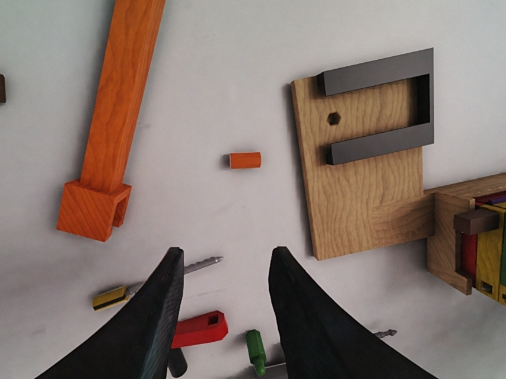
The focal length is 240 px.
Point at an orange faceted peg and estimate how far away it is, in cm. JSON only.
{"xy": [238, 159], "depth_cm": 17.4}
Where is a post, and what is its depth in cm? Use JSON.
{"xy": [128, 53], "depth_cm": 13.9}
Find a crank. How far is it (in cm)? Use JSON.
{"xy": [188, 328], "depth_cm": 20.3}
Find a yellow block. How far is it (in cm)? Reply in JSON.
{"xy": [493, 246], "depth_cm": 16.2}
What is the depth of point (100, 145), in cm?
15.1
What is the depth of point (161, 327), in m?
0.070
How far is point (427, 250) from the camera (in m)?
0.209
